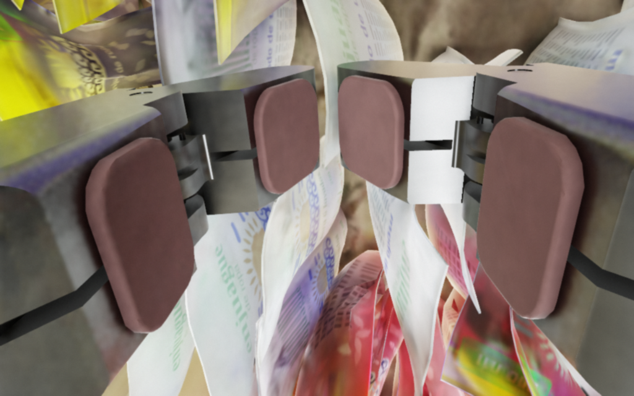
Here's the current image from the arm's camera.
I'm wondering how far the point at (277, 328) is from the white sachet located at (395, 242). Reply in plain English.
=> Somewhere around 3.6 in.
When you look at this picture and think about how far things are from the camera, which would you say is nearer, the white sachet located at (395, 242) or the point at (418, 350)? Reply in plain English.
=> The point at (418, 350), it seems.
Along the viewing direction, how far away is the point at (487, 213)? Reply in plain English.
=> The point at (487, 213) sits about 2.8 in away.
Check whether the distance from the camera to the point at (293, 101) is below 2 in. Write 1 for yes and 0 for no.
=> 0
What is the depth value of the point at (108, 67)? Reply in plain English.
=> Roughly 9.1 in from the viewpoint.
